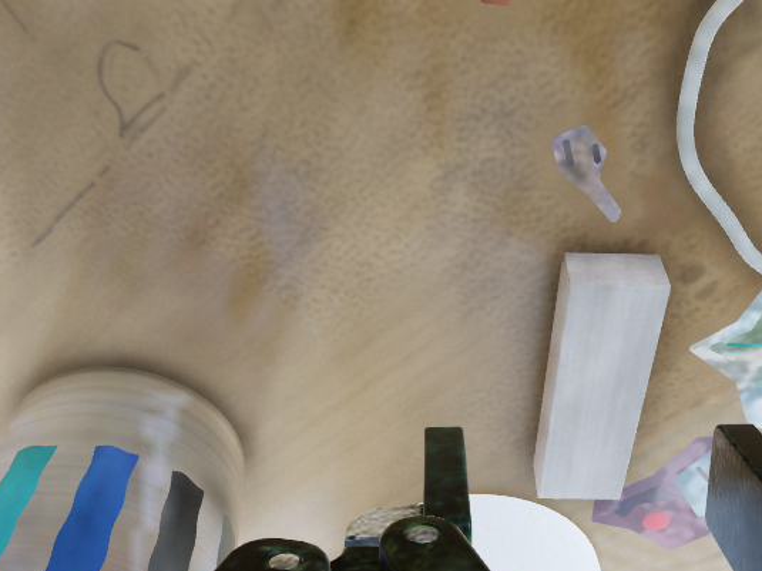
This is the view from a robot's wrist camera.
<question>I'm wondering whether the wooden block is less wide than 50 millimeters. Format: JSON</question>
<answer>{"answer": true}</answer>
<question>The white cable located at 691,71 to the wooden block located at 591,442, how far? Measure in mm. Format: JSON</question>
<answer>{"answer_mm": 100}</answer>
<question>Which object has the greater depth, the white cable or the wooden block? Format: JSON</question>
<answer>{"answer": "wooden block"}</answer>
